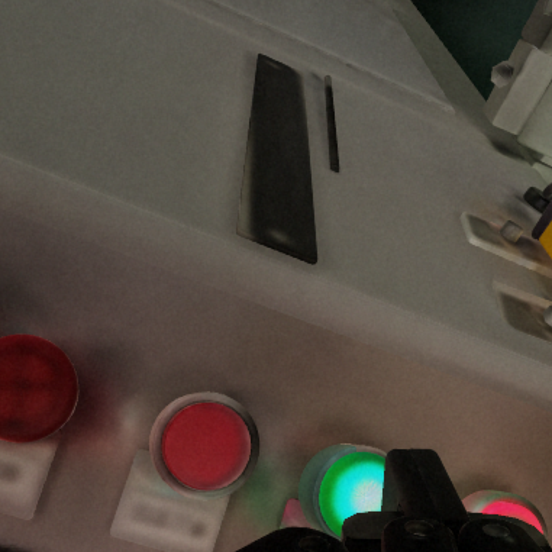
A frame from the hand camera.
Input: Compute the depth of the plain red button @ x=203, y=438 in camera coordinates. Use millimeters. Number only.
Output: 201
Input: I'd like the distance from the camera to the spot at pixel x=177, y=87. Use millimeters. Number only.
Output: 335
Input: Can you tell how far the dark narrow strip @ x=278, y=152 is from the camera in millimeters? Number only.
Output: 307
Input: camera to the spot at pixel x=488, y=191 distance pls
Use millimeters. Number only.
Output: 405
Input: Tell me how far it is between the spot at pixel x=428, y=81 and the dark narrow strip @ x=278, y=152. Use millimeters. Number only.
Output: 317
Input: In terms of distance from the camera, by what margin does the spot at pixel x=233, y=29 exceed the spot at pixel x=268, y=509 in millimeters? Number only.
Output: 254
